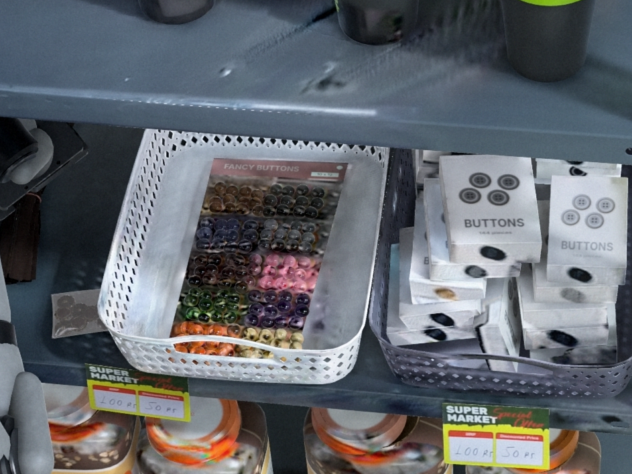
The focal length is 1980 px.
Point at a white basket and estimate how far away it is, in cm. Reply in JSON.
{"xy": [186, 176], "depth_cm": 209.6}
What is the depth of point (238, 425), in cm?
207.8
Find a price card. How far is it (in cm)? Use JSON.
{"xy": [130, 383], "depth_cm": 193.5}
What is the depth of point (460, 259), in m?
1.824
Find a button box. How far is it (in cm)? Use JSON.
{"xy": [482, 231], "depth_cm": 181.8}
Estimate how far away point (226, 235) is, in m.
2.024
